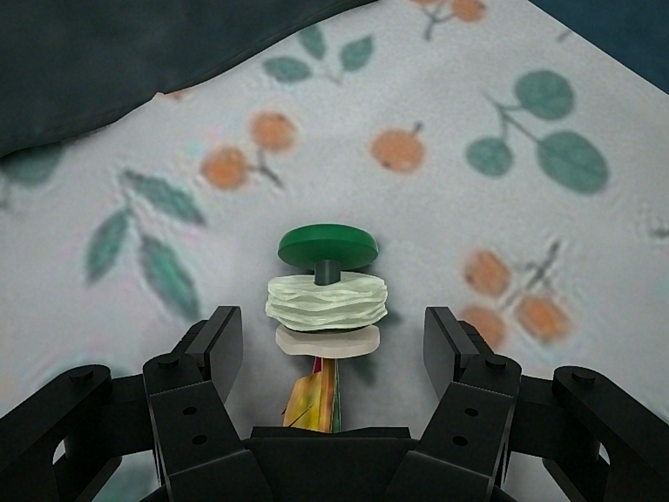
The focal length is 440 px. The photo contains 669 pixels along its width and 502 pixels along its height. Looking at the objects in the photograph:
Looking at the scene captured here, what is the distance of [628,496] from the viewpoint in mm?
80

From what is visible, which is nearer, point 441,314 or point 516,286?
point 441,314

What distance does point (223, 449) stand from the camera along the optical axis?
0.234 feet

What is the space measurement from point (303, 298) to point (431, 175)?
9.1 cm

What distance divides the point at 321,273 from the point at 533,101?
140 mm

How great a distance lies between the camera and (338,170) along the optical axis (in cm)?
20.0

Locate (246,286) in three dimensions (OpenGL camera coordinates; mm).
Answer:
(-37, -15, -183)

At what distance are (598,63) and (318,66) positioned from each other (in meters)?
0.140

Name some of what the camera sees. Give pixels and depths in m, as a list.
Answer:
- feathered toy (335, 314): 0.139 m

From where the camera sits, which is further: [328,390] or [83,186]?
[83,186]

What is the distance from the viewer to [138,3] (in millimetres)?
220

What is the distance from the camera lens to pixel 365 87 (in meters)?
0.215

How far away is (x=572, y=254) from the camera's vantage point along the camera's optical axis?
0.188m

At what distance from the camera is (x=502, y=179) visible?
19.9 cm

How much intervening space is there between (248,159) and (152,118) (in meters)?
0.052

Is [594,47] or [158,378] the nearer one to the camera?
[158,378]

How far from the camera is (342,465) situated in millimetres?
76

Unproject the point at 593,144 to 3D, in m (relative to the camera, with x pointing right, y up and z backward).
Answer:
(0.121, 0.050, -0.205)
